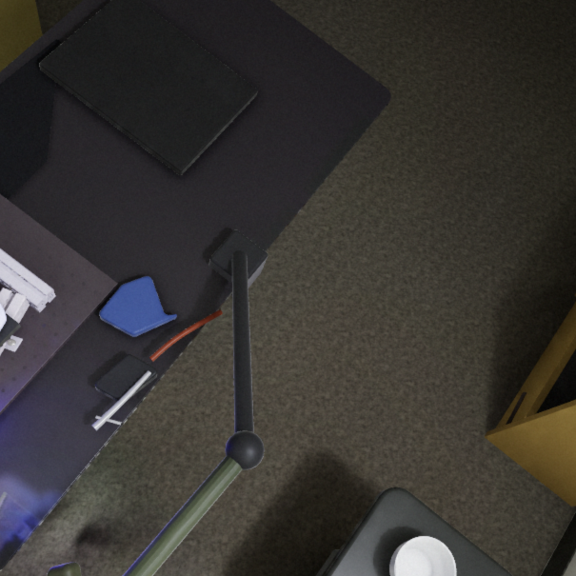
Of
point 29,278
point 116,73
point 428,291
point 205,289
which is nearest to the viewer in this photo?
point 29,278

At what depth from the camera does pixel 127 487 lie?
1857mm

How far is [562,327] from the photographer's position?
2.191 metres

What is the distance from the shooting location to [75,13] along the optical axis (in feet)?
4.821

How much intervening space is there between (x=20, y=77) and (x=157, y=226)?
392mm

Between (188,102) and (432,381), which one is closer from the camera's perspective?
(188,102)

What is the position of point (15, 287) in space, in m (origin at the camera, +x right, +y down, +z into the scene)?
(-0.454, 0.000, 1.200)

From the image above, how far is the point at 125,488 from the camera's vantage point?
1856 millimetres

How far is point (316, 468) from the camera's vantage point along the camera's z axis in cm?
196.8

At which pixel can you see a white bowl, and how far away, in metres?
(414, 566), 1.482 metres

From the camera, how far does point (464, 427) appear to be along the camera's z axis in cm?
209.5

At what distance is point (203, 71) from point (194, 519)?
0.901 meters

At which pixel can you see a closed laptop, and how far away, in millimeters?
[136, 83], 1413 millimeters

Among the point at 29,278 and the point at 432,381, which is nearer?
the point at 29,278

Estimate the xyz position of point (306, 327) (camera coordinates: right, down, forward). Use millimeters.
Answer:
(54, 120, 2110)

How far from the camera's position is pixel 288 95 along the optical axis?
1.499 m

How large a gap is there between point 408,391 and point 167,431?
2.353 ft

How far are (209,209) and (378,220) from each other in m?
1.013

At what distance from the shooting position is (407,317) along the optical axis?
86.05 inches
